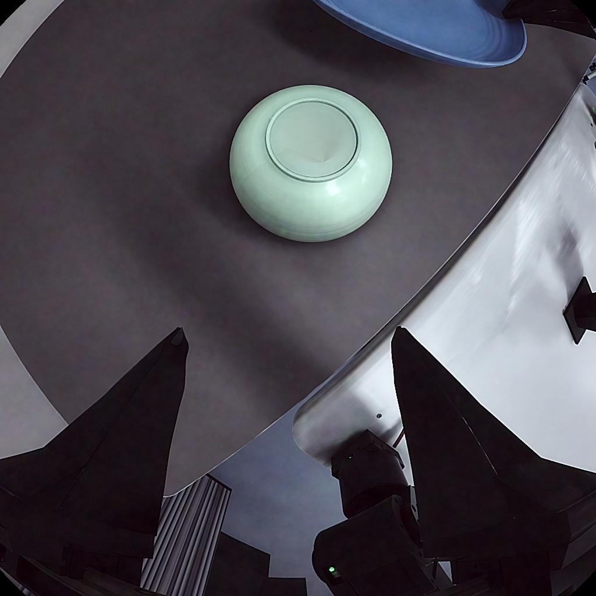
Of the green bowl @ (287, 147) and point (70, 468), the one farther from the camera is the green bowl @ (287, 147).
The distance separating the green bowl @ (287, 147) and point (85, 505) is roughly 19 centimetres.
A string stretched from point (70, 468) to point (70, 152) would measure 33 centimetres.
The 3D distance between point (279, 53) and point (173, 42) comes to 12 centimetres.
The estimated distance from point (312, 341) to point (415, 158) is 19 centimetres.
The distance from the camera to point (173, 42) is 19 centimetres.
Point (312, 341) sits 24 centimetres from the camera.
